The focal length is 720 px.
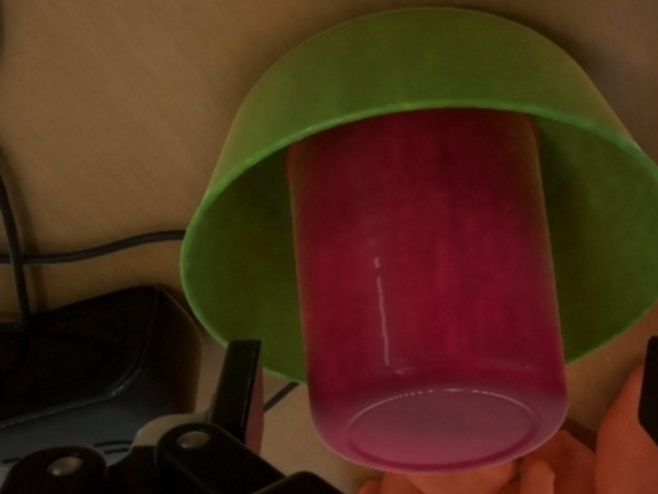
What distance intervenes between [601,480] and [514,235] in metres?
0.207

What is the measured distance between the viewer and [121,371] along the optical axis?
0.233m

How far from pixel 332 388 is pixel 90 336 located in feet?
0.424

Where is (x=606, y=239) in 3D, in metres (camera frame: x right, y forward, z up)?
(0.076, 0.197, 0.002)

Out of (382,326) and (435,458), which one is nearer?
(382,326)

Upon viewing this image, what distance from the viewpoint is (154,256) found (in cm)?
24.4

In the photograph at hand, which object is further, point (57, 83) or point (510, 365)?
point (57, 83)

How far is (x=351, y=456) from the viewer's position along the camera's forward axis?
6.62 inches

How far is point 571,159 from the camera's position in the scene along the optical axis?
205mm

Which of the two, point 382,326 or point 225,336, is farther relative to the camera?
point 225,336

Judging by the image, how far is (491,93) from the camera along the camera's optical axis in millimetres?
132

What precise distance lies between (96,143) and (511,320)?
0.125 metres

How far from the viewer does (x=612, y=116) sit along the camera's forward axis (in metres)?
0.150

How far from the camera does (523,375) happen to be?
0.141m

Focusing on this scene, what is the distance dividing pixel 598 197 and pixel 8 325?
0.680 ft

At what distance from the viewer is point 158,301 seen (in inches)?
9.83

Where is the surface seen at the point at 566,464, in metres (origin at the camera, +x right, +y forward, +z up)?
(0.114, 0.347, -0.105)
